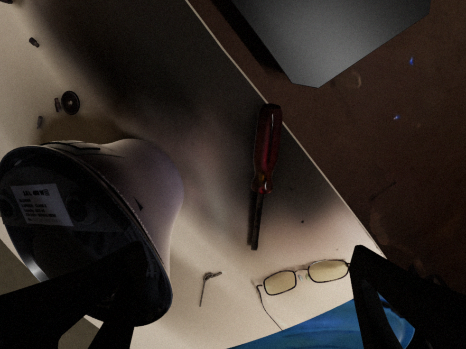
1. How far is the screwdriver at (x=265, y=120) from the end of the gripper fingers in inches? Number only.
7.0
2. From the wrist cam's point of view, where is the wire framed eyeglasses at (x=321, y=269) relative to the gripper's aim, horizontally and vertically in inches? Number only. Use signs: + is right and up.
[+3.7, -8.3]
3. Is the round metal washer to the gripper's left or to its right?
left
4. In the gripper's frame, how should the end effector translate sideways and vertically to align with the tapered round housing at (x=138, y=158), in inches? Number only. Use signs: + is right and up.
[-4.3, -0.9]
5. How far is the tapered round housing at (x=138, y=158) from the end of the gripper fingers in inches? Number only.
7.4
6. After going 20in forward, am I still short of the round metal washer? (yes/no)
No.
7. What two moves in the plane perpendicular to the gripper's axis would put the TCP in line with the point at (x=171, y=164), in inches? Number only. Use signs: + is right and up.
[-3.7, -2.0]
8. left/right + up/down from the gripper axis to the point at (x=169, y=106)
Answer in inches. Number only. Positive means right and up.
[-3.6, +0.6]
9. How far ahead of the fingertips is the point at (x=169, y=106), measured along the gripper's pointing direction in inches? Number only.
8.2
